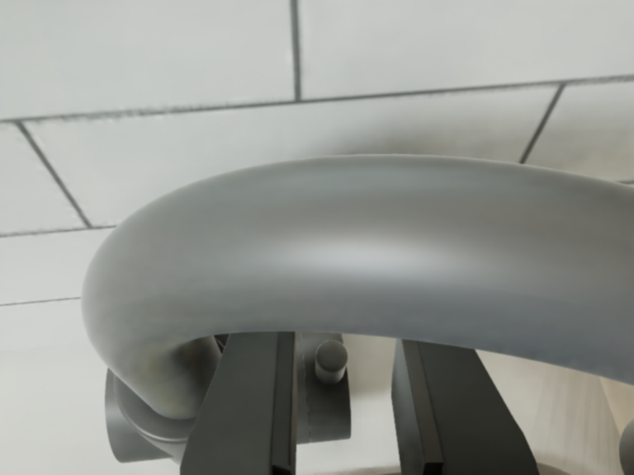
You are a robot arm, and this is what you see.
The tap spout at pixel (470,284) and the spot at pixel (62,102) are 3.1 inches apart.
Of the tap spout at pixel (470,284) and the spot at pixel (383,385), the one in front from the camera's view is the tap spout at pixel (470,284).
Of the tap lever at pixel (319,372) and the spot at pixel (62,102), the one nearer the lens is the spot at pixel (62,102).
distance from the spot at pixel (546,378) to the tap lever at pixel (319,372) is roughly 3.6 inches
